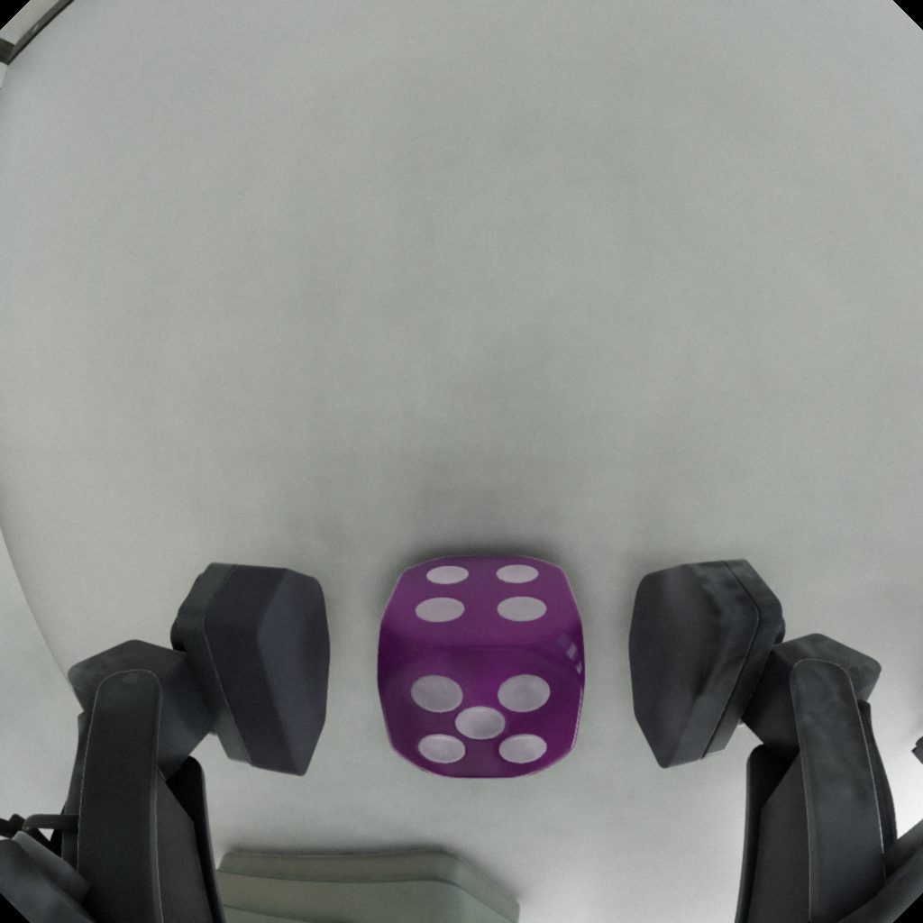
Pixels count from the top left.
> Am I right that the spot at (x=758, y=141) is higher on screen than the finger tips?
Yes.
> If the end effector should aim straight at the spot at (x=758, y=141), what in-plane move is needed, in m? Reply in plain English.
Move 0.075 meters right and 0.118 meters up to align with the spot at (x=758, y=141).
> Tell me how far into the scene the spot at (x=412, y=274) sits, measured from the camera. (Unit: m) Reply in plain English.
Close to 0.089 meters.
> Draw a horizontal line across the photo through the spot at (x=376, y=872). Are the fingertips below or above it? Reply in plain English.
The fingertips appear above the spot at (x=376, y=872) in the photo.
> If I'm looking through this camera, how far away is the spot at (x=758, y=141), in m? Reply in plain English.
Around 0.074 meters.
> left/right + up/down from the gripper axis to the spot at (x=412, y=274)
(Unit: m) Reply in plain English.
Aligning the claw with the spot at (x=412, y=274) in the end effector's frame takes 0.015 meters left and 0.072 meters up.
